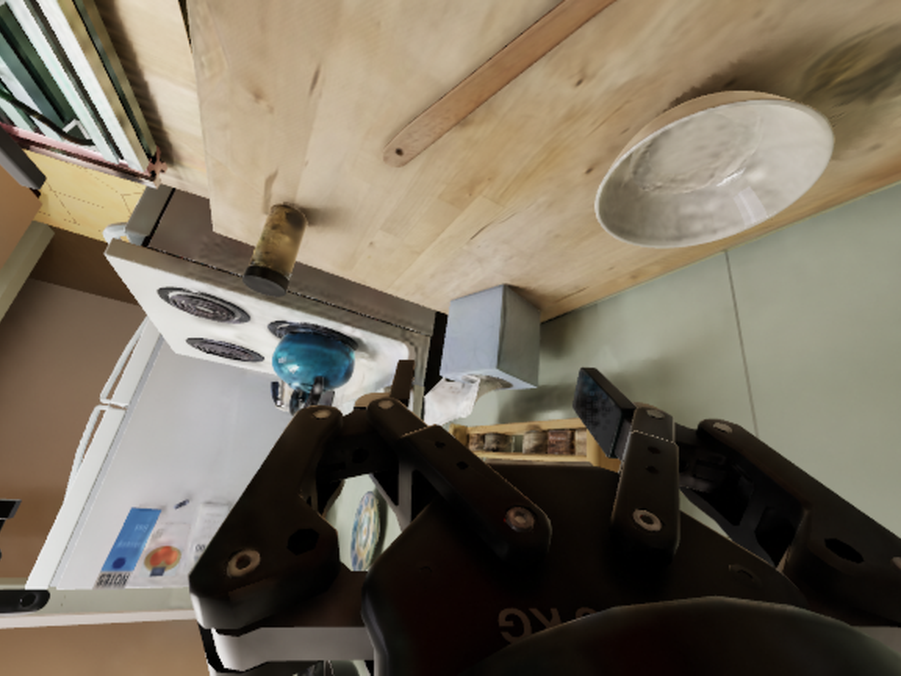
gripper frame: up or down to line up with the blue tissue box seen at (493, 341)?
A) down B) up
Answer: A)
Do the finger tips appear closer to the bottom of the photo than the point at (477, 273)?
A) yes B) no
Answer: A)
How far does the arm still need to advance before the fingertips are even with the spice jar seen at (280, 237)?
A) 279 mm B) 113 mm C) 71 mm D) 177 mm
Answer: A)
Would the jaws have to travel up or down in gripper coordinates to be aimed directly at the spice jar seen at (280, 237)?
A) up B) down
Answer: A)
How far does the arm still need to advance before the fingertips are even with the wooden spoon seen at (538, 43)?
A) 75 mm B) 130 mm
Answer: B)
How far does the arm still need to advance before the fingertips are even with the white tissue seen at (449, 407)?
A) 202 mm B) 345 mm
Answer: B)
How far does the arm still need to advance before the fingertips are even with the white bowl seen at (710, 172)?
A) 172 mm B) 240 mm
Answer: A)
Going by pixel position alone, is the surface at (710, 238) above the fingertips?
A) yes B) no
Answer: A)
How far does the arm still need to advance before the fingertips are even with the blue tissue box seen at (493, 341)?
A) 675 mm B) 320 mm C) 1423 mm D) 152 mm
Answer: B)
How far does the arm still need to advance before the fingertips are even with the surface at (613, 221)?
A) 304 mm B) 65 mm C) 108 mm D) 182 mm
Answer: D)
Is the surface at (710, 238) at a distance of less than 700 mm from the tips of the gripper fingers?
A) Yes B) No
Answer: A)
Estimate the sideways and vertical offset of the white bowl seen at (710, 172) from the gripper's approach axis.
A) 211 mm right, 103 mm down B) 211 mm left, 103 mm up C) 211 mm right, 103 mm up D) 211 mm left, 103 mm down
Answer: C)
